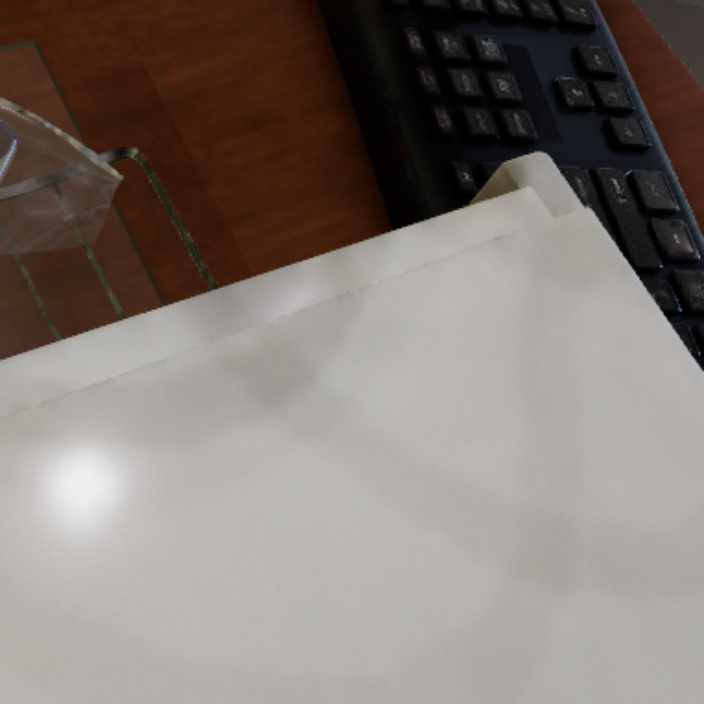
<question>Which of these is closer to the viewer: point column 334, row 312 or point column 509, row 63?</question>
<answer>point column 334, row 312</answer>
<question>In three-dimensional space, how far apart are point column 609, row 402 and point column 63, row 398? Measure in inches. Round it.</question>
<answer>4</answer>
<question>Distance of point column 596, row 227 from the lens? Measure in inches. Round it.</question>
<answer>12</answer>
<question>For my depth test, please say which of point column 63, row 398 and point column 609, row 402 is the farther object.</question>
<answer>point column 609, row 402</answer>
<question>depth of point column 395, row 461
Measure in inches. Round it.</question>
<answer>10</answer>
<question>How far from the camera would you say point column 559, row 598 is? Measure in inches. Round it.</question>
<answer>10</answer>
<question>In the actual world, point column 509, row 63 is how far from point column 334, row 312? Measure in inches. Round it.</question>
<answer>14</answer>
